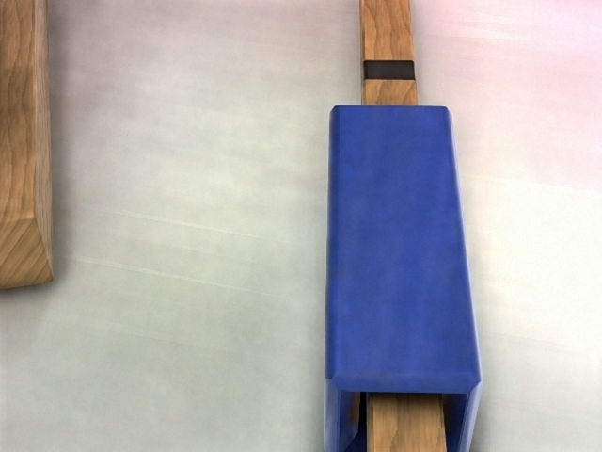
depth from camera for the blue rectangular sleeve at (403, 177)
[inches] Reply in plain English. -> The blue rectangular sleeve at (403, 177) sits about 9.9 inches away.
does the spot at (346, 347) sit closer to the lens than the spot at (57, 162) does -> yes
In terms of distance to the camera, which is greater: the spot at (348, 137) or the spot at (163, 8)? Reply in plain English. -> The spot at (163, 8) sits farther back.
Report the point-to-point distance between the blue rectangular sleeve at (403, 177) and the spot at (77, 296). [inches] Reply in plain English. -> Approximately 3.7 inches.
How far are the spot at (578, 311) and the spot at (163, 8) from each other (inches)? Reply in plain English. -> Looks like 7.6 inches.
